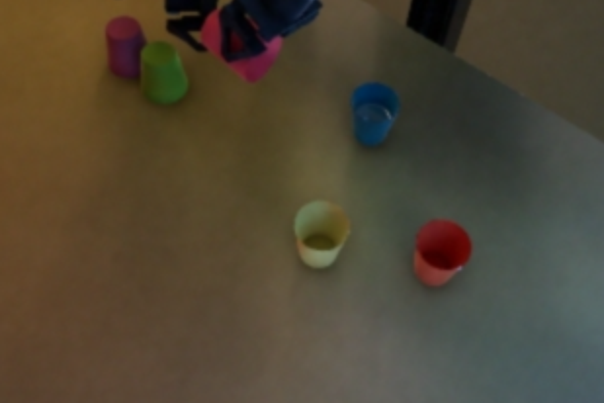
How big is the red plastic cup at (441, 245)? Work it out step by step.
Physical size ≈ 8.8 cm
Opposite edges: (416, 271), (460, 227)
Size in the image = √((460 - 416)² + (271 - 227)²) = 62 px
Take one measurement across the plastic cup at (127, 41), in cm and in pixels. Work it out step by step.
Physical size ≈ 10.1 cm
Opposite edges: (127, 16), (127, 78)
Size in the image = 78 - 16 = 62 px
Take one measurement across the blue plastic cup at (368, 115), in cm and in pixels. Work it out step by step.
Physical size ≈ 9.5 cm
Opposite edges: (357, 138), (384, 84)
Size in the image = √((384 - 357)² + (138 - 84)²) = 60 px
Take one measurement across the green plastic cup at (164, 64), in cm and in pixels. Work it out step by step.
Physical size ≈ 10.0 cm
Opposite edges: (164, 41), (164, 103)
Size in the image = 103 - 41 = 62 px
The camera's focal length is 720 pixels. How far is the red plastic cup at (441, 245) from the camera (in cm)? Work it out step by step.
Depth = focal length × physical size / size in the image = 720 × 8.8 / 62 = 102.2 cm
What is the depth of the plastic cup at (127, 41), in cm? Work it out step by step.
Depth = focal length × physical size / size in the image = 720 × 10.1 / 62 = 117.3 cm
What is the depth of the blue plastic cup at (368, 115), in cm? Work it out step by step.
Depth = focal length × physical size / size in the image = 720 × 9.5 / 60 = 114.0 cm
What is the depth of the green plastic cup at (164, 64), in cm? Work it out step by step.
Depth = focal length × physical size / size in the image = 720 × 10.0 / 62 = 116.1 cm
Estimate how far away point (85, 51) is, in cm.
121.1
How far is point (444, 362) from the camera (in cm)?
96.9
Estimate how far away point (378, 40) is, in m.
1.279
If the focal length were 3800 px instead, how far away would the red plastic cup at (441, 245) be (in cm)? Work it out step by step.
Depth = focal length × physical size / size in the image = 3800 × 8.8 / 62 = 539.4 cm
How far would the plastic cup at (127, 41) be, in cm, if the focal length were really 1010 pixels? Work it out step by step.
Depth = focal length × physical size / size in the image = 1010 × 10.1 / 62 = 164.5 cm
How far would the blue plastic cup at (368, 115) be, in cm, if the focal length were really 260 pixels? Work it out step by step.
Depth = focal length × physical size / size in the image = 260 × 9.5 / 60 = 41.2 cm
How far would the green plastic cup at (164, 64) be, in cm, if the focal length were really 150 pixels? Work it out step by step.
Depth = focal length × physical size / size in the image = 150 × 10.0 / 62 = 24.2 cm
